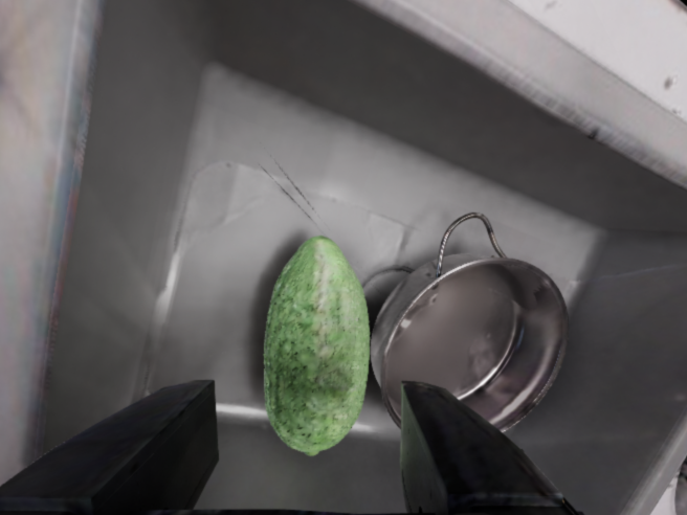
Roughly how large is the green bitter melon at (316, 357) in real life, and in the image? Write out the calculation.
Physical size ≈ 8.6 cm
Endpoints: (316, 236), (316, 454)
Size in the image = 454 - 236 = 218 px
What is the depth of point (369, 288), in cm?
16.7
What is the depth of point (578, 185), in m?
0.134
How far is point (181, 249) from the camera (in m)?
0.139
